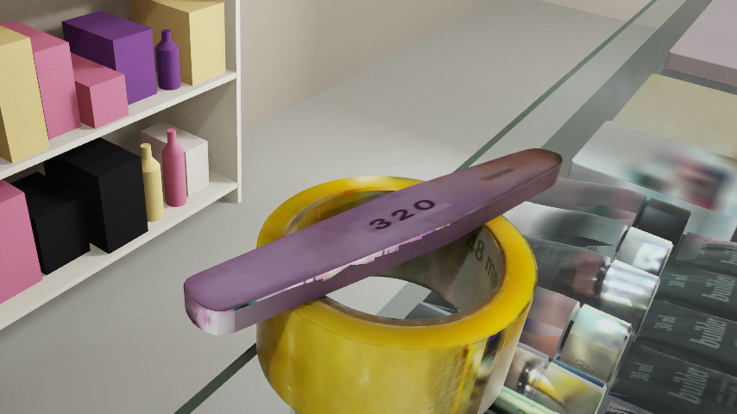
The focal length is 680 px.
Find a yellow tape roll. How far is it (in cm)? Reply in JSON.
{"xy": [309, 342], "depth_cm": 22.7}
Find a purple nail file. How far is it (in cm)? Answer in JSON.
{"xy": [342, 249], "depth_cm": 23.7}
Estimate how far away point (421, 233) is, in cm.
24.8
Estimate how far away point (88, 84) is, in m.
1.635
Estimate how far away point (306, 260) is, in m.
0.231
